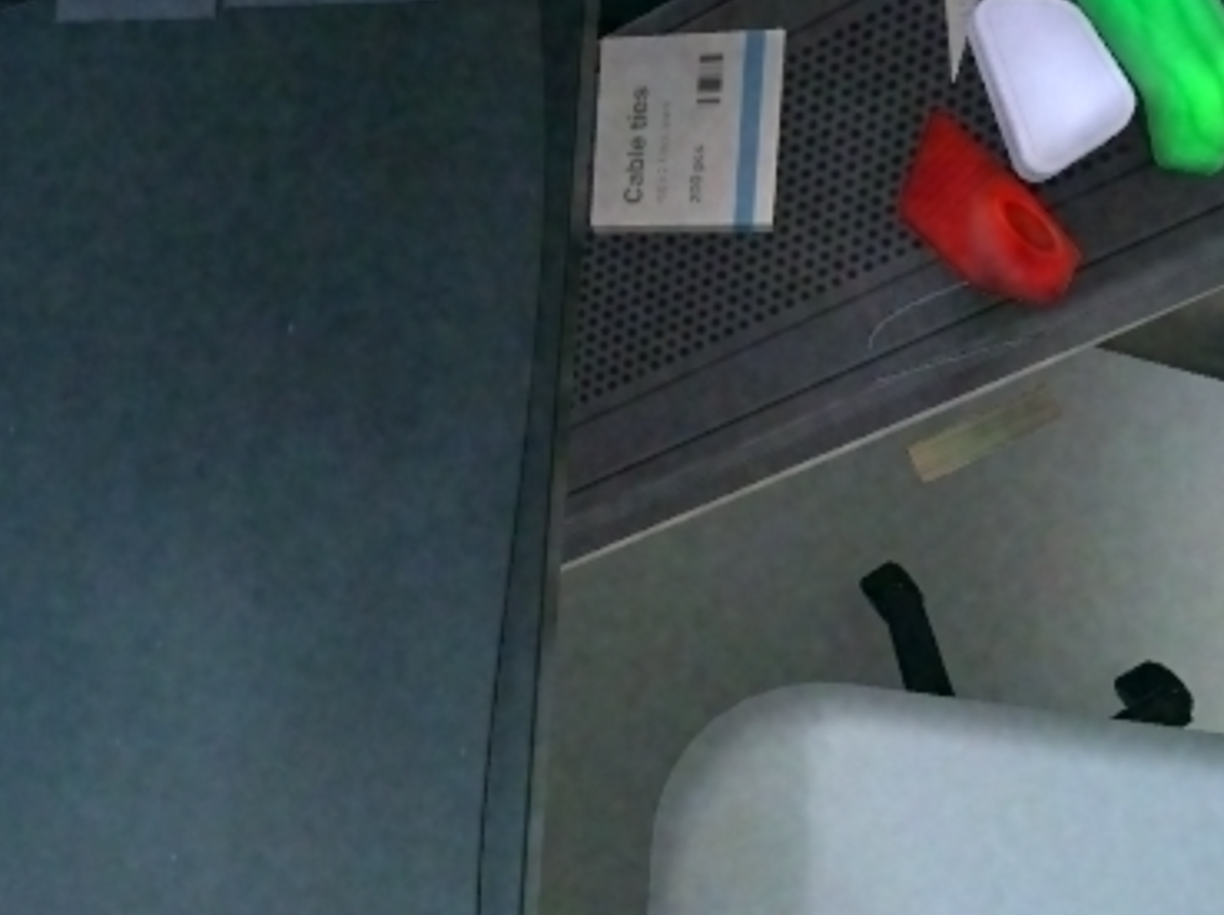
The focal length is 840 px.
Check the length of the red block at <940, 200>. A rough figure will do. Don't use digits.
Eight centimetres
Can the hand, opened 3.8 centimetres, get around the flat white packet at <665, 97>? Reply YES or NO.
NO
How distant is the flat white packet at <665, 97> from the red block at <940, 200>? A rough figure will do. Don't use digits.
Twelve centimetres
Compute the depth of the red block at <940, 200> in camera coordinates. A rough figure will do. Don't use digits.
Thirty-four centimetres
